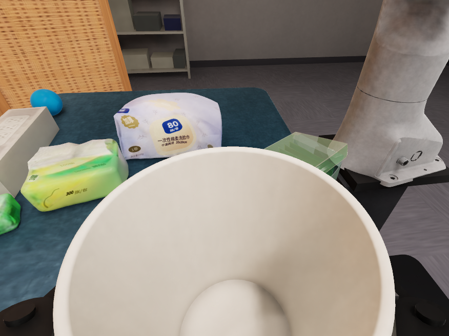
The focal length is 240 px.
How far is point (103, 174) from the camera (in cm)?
39.5
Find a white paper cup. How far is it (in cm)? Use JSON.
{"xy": [243, 269], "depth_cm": 12.5}
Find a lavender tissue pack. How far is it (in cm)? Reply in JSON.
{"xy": [140, 129], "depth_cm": 46.0}
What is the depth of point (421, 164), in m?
0.470
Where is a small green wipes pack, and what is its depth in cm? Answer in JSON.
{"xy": [2, 208], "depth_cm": 35.8}
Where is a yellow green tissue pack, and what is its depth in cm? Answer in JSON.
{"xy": [65, 176], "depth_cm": 37.8}
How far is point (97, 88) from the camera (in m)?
1.070
